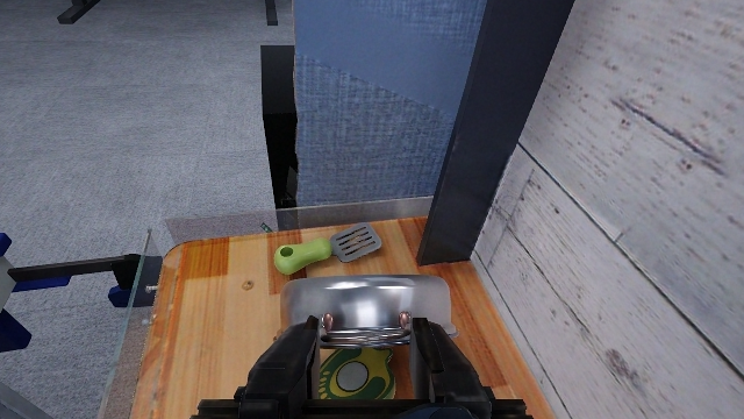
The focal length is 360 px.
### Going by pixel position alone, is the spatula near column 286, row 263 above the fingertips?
Yes

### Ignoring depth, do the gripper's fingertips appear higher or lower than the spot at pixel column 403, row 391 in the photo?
Higher

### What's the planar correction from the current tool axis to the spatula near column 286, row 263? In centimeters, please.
6.4 cm left / 1.5 cm down

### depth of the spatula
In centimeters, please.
About 28.2 cm

